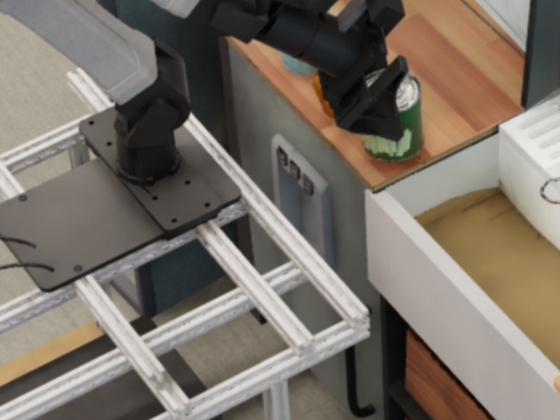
What distance separates the can at pixel (383, 145) from the camera? Round it.
2.5 m

How far back from the lens is the point at (209, 371)? Round it.
3.0 m

What is the distance between the camera and the point at (125, 239)? Round it.
2.5 m

Along the viewing direction, how far away is the point at (210, 219)? Round it.
2.5 m

From where this photo was taken, how far away is the point at (494, 24)? Round it.
2.7 m

Estimate the camera's range to the point at (175, 328). Round it.
2.4 m

Tell me the distance from the camera to the point at (463, 414). Round it.
2.6 m

